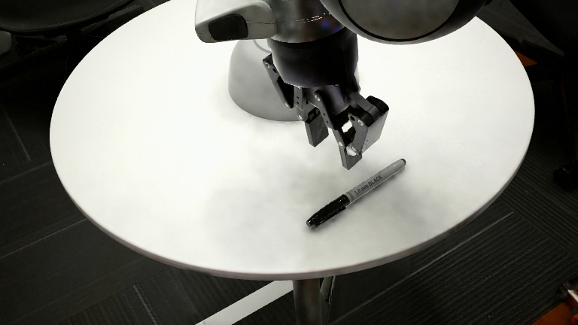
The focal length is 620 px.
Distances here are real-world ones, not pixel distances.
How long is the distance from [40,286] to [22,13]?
0.721 m

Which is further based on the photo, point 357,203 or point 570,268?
point 570,268

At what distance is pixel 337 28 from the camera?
471mm

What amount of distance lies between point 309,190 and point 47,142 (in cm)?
146.0

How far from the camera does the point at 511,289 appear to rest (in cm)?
141.5

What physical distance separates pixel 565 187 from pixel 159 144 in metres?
1.245

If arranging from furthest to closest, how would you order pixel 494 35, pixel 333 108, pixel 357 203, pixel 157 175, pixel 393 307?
pixel 393 307, pixel 494 35, pixel 157 175, pixel 357 203, pixel 333 108

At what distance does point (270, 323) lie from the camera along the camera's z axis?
54.68 inches

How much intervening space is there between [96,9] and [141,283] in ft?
2.467

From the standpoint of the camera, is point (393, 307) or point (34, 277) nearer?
point (393, 307)

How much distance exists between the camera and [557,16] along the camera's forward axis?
141.9 centimetres

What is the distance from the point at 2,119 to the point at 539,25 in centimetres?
161.4

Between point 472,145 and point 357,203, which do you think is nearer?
point 357,203

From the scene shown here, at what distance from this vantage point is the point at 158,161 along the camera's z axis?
71.1 centimetres

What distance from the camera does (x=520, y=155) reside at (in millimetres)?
679

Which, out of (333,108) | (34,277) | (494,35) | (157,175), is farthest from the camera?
(34,277)

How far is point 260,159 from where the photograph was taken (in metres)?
0.701

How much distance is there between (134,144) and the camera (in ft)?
2.411

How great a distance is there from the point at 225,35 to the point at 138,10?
1.891m

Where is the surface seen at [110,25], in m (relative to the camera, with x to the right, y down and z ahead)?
(-0.606, -0.466, 2.112)

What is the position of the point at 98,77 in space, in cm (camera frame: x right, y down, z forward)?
(-25.8, -11.4, 84.2)

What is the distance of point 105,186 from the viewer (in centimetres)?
68.6

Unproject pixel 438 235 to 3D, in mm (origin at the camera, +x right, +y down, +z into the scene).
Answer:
(146, 71, 607)
